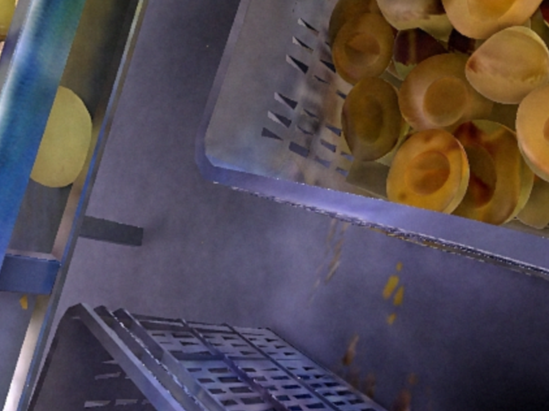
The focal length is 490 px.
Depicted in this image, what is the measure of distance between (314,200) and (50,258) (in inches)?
5.86

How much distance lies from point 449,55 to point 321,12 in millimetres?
167

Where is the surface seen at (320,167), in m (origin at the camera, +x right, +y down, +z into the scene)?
(0.046, -0.038, 0.496)

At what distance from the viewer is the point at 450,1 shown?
0.30m

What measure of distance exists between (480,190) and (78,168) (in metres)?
0.25

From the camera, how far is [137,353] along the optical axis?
423 mm

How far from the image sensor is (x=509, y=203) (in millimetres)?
303

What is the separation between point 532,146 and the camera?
0.28m

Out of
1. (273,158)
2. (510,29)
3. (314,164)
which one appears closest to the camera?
(510,29)

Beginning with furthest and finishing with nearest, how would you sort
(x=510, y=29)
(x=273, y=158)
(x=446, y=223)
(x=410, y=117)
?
(x=273, y=158), (x=410, y=117), (x=510, y=29), (x=446, y=223)

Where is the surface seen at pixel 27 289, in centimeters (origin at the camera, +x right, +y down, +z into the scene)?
(-11.6, 4.0, 23.5)

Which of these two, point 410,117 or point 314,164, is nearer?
point 410,117

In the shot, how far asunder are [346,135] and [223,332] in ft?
0.96

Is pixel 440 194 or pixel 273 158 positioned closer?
pixel 440 194

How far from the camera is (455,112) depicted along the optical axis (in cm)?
34.3

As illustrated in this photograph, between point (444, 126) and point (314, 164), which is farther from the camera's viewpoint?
point (314, 164)

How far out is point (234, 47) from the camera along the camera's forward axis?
39.8cm

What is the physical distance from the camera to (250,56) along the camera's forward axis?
411 millimetres

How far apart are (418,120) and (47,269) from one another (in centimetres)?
25.2

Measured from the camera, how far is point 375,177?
1.599ft

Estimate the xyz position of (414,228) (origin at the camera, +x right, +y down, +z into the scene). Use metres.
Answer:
(0.072, 0.012, 0.252)

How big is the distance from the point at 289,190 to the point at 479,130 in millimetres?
130

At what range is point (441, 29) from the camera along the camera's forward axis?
1.107 feet
